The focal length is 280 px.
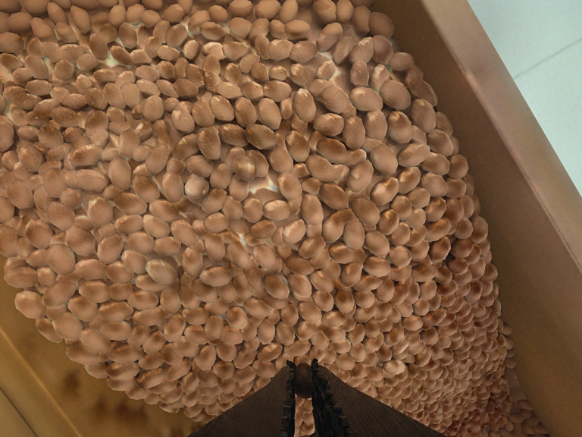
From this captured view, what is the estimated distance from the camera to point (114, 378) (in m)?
0.159

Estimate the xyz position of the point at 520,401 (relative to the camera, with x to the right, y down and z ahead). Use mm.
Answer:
(246, 196, 303)

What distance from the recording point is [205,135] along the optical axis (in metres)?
0.140

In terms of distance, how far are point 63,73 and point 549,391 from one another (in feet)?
1.372

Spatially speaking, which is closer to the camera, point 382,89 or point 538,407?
point 382,89

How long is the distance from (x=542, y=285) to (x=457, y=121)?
101mm

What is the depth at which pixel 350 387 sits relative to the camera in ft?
0.291

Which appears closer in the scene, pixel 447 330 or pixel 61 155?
pixel 61 155

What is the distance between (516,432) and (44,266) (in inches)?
17.96

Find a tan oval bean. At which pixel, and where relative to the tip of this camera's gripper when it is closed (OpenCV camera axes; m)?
(155,265), offset (-0.076, -0.046, 0.022)

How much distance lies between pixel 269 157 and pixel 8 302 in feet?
0.492

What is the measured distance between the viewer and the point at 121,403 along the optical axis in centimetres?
16.4

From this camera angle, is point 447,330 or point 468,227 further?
point 447,330

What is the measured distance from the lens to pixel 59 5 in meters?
0.161

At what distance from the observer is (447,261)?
0.175m

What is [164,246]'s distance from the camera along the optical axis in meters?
0.152

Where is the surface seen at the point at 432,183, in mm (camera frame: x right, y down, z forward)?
(72, -18, 145)

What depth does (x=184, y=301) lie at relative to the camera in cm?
15.8
